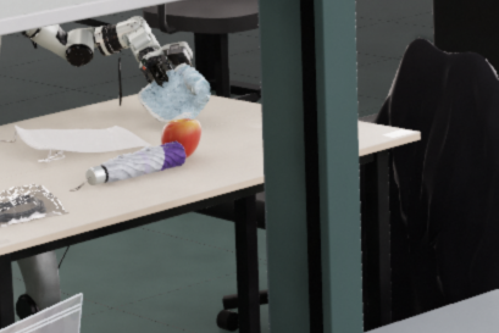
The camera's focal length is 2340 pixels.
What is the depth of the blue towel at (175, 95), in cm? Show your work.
Physical size ≈ 13.5 cm
Endpoints: (154, 117), (198, 73)
Size in the image = √((198 − 154)² + (117 − 73)²) = 62 px
Distance from the camera = focal length × physical size / size in the image = 2340 × 13.5 / 62 = 509.5 cm
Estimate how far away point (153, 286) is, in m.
6.620
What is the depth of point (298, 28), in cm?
418.6
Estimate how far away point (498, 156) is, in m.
5.189
